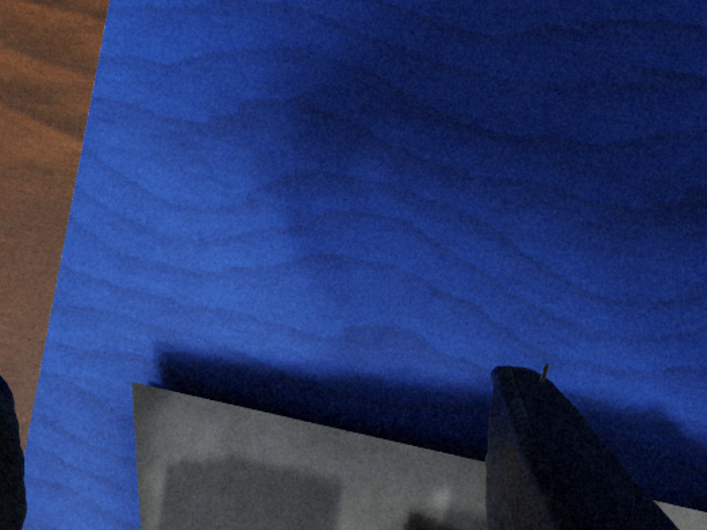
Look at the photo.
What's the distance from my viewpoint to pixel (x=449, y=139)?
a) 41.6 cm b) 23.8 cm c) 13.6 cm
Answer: c)
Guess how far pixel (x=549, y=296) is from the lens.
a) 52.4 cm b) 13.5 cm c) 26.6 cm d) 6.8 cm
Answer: b)
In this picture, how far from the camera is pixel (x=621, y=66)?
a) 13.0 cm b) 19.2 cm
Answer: a)
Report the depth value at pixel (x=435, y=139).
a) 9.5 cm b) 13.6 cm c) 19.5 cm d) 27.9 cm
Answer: b)
